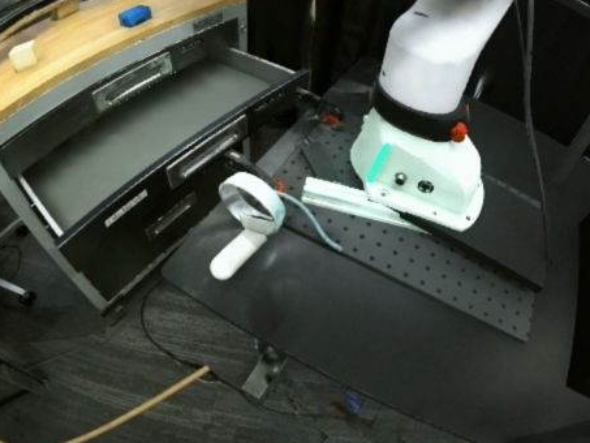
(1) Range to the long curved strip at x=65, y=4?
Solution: Approximately 677mm.
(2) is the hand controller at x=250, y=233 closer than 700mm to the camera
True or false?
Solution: true
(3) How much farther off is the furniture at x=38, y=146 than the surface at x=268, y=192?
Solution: 112mm more distance.
